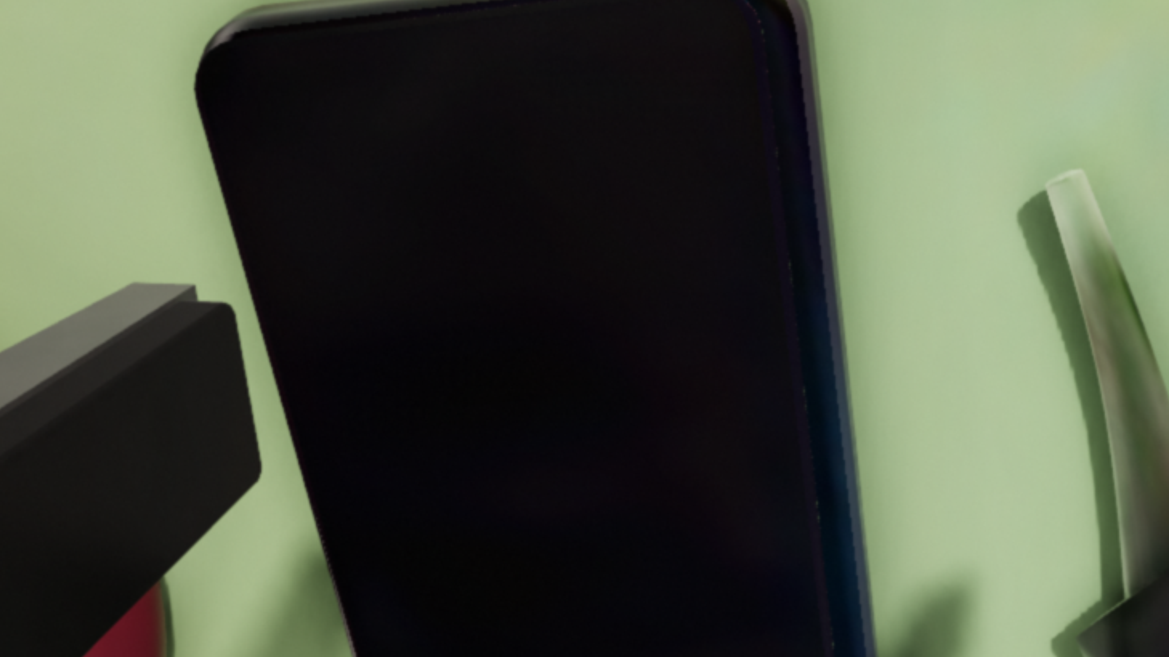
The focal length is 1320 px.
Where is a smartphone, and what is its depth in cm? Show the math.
Position in the image: (512, 300)
Edge pixels: (316, 524), (857, 466)
Size in the image = √((857 − 316)² + (524 − 466)²) = 544 px
Actual size ≈ 7.6 cm
Depth = focal length × actual size ÷ size in the image = 1320 × 7.6 ÷ 544 = 18.4 cm
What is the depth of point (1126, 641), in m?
0.183
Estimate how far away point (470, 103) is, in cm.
16.1
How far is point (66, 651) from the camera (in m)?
0.067
